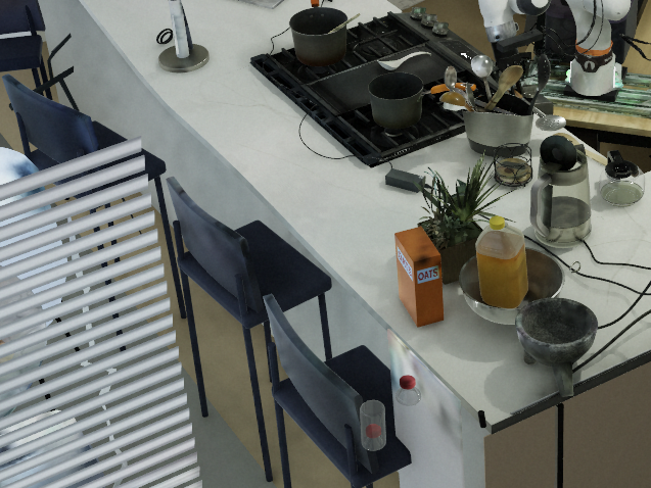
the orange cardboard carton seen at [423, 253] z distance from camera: 4.05 m
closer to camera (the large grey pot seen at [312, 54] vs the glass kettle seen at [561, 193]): the glass kettle
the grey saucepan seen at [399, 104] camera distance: 4.80 m
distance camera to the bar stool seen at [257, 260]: 4.86 m
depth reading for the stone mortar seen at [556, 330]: 4.00 m
